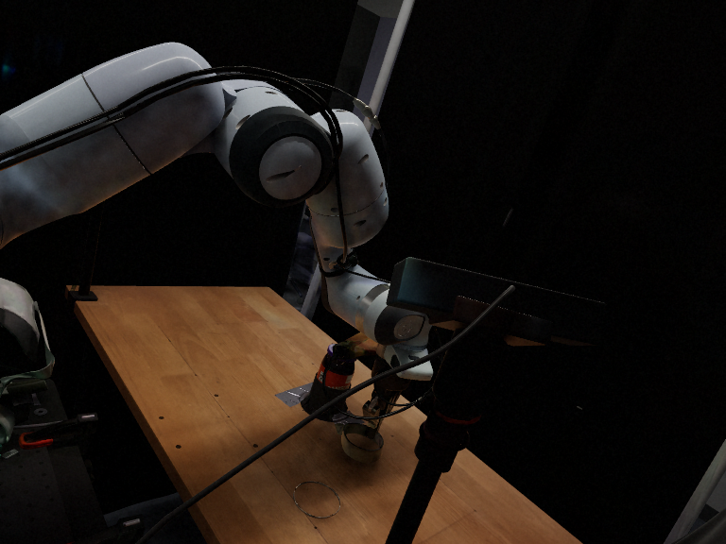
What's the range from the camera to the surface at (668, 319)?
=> 109.3 cm
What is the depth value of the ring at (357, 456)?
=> 93.8 cm
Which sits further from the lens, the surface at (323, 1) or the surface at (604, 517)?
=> The surface at (323, 1)
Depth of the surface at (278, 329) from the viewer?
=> 139.5 cm
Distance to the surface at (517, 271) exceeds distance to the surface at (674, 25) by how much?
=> 31.6 cm
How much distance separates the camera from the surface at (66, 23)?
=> 108.2 cm
